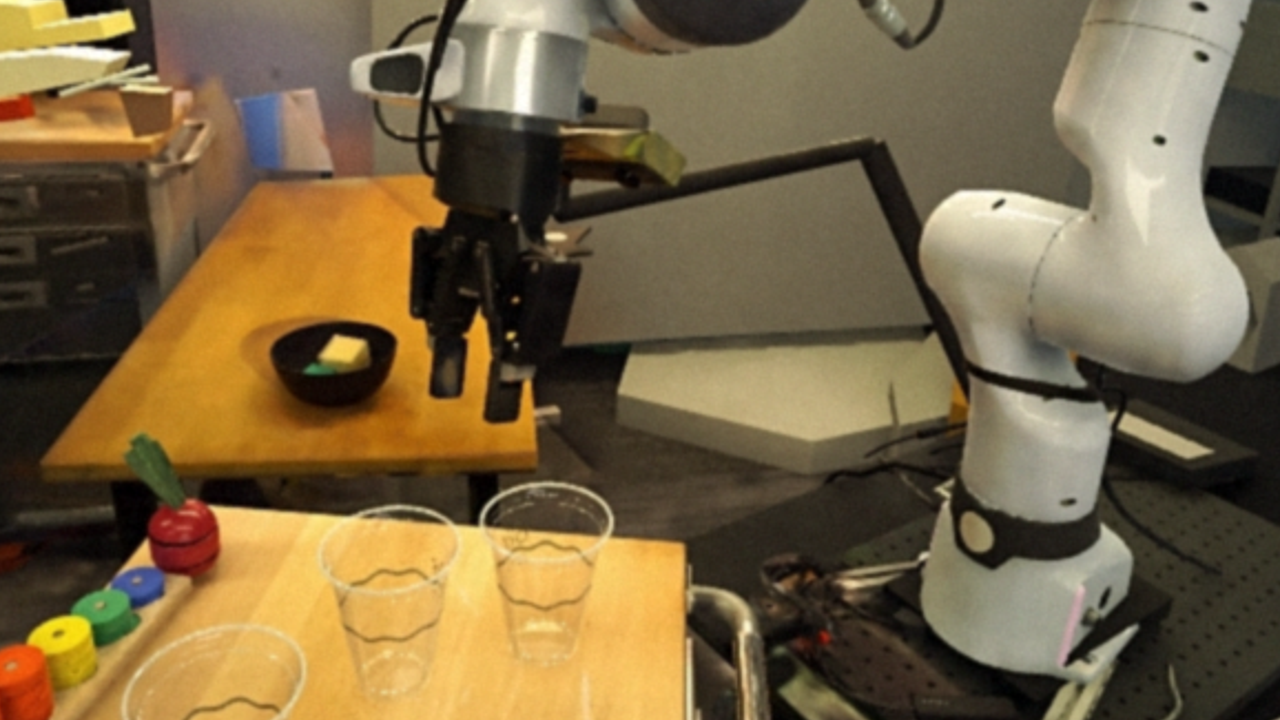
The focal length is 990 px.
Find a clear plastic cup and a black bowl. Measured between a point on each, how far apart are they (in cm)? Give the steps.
Clear plastic cup: at (534, 537), depth ~ 74.5 cm
Black bowl: at (357, 384), depth ~ 132.3 cm
Gap in the image plane ~ 29.7 cm
Depth gap = 132.3 - 74.5 = 57.8 cm
Straight-line distance = sqrt(gap in the image plane**2 + depth gap**2) = sqrt(29.7**2 + 57.8**2) = 65.0 cm
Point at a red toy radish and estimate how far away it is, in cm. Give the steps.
Position in the image: (147, 466)
Edges: (126, 452), (195, 540)
Size in pixels = sqrt((195 - 126)**2 + (540 - 452)**2) = 112 px
Actual size ~ 8.6 cm
Depth = focal length * actual size / size in pixels = 990 * 8.6 / 112 = 76.0 cm
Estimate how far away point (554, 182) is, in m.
0.574
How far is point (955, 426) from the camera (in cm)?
107.0
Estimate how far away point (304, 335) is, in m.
1.429
